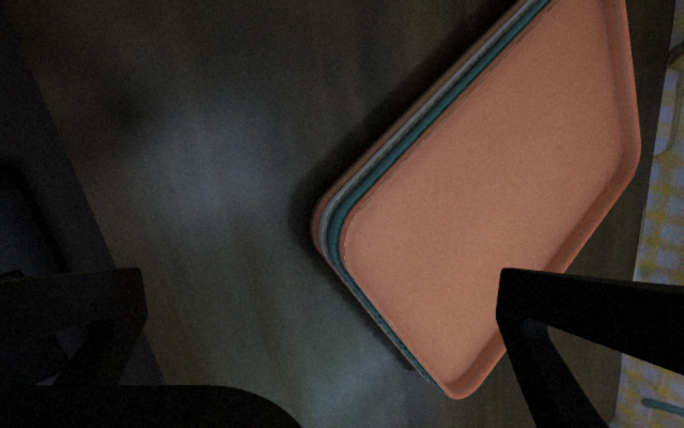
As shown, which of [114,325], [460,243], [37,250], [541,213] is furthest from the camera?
[37,250]

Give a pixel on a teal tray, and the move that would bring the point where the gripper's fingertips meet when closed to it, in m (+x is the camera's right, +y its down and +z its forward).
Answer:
(336, 218), offset (0.002, -0.017, 0.131)

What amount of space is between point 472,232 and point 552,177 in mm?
102

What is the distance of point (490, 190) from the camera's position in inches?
12.13

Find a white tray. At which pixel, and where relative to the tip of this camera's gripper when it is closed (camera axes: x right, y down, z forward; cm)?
[445,87], offset (7.2, -10.2, 16.1)

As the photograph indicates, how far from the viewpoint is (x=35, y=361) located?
0.682 meters

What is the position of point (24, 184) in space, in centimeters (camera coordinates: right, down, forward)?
(-53.9, -5.0, 69.9)

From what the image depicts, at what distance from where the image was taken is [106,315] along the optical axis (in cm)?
8.7

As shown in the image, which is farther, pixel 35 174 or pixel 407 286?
pixel 35 174

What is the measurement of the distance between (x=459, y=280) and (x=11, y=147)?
0.836 m

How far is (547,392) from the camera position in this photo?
0.265ft

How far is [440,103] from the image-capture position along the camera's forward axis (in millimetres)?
261

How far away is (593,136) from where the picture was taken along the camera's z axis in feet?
1.224

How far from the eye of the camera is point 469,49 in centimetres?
29.3

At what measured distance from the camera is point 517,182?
325 mm

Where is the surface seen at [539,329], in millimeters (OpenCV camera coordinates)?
(43, 25, 90)

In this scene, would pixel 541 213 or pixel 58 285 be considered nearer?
pixel 58 285

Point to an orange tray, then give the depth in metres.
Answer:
(574, 101), 0.341 metres

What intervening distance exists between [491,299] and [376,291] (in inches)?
5.14

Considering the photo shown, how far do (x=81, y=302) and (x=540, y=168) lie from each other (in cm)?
33.9
